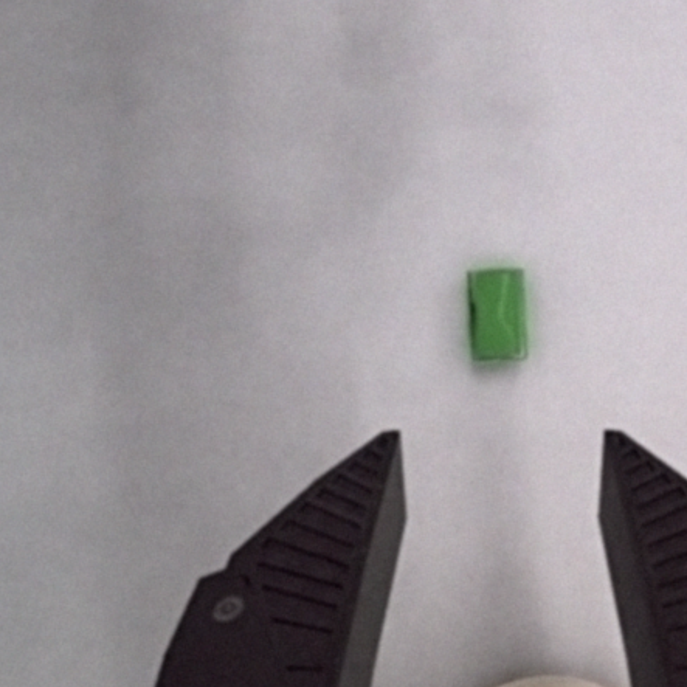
sensor-to-spot at (65,53) distance (cm): 33.4
depth at the spot at (379,605) (cm): 14.0
closer one (the spot at (160,473), the spot at (300,497)): spot at (300,497)
measured depth of the spot at (529,253) (cm): 27.1
farther from camera (the spot at (436,61) vs the spot at (293,576)): spot at (436,61)
